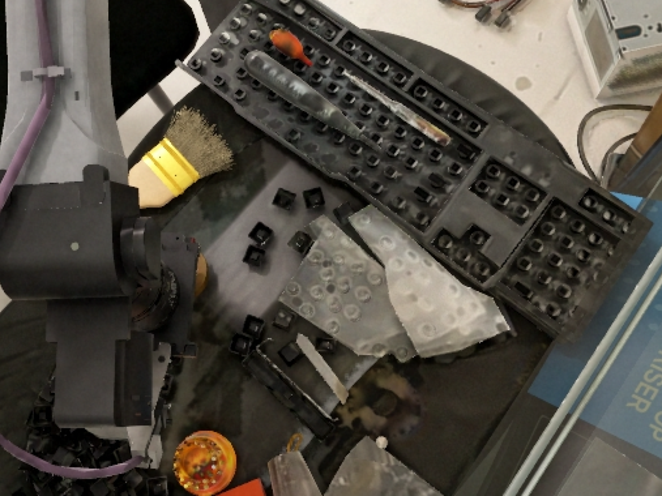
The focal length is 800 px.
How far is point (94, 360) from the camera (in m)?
0.468
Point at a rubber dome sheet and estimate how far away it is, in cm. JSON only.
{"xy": [362, 308], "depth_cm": 69.8}
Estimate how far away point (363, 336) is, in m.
0.692
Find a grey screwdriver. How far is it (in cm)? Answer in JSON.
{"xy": [334, 119], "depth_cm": 72.3}
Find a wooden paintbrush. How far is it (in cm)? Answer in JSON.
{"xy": [183, 142], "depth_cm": 74.3}
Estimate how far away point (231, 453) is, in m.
0.668
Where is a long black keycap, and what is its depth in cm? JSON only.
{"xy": [265, 373], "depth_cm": 69.4}
